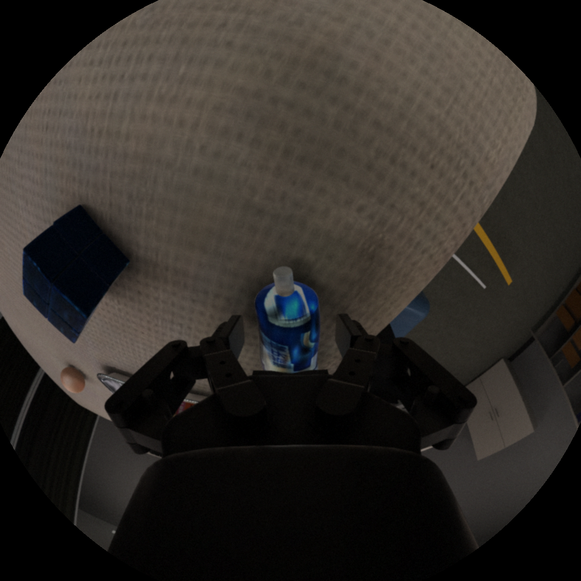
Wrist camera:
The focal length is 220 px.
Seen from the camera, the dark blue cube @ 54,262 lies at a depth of 71 mm.
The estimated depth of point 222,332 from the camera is 120 mm.
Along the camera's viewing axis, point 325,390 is 61 mm out.
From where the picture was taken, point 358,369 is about 74 mm away.
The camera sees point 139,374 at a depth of 73 mm.
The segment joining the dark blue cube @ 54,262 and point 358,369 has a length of 164 mm.
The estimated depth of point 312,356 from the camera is 152 mm.
